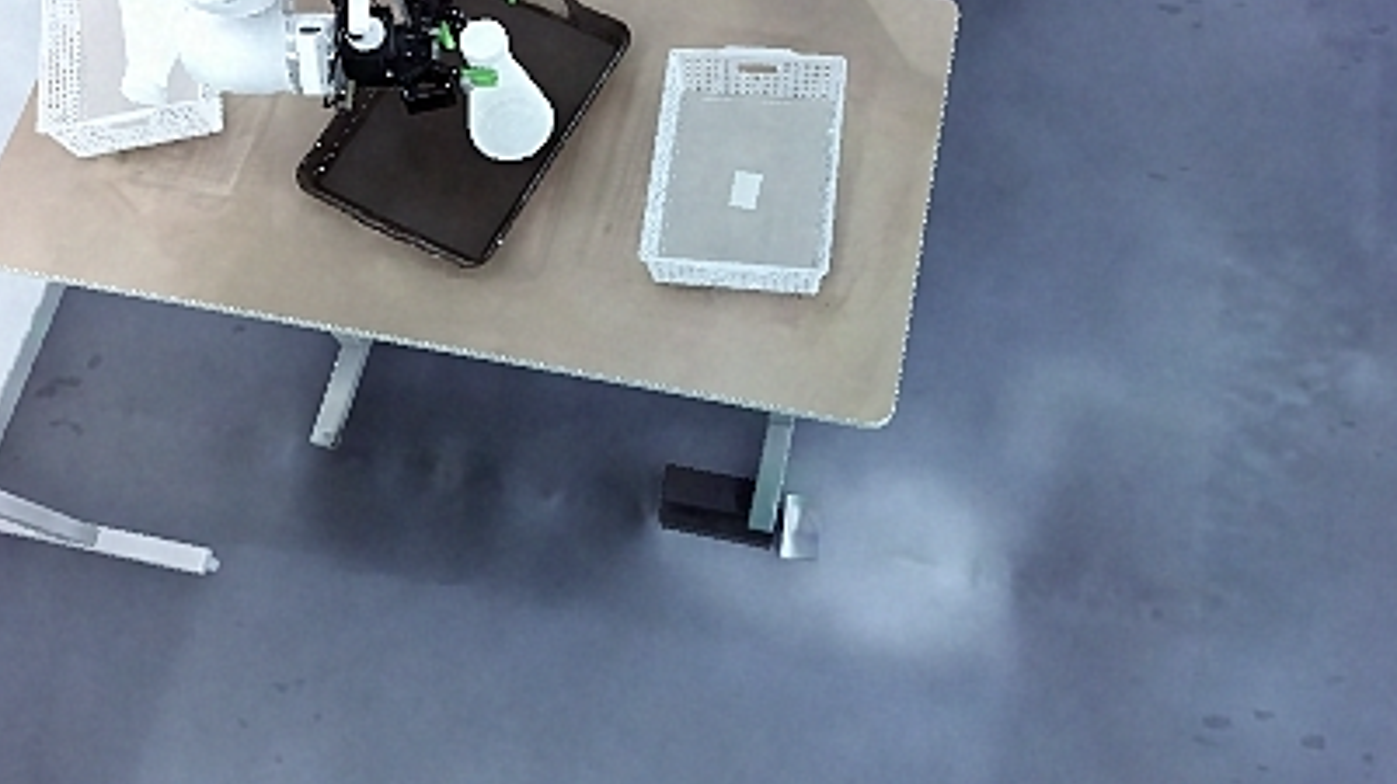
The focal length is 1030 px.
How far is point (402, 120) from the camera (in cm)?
133.3
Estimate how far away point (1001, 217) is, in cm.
222.3
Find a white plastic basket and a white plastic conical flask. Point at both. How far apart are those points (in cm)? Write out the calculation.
White plastic basket: at (719, 165), depth ≈ 127.9 cm
White plastic conical flask: at (513, 109), depth ≈ 122.6 cm
Offset in the image plane ≈ 25.3 cm
Depth offset = 127.9 - 122.6 = 5.3 cm
Distance = √(offset in the image plane² + depth offset²) = √(25.3² + 5.3²) = 25.8 cm
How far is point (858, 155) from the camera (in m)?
1.271
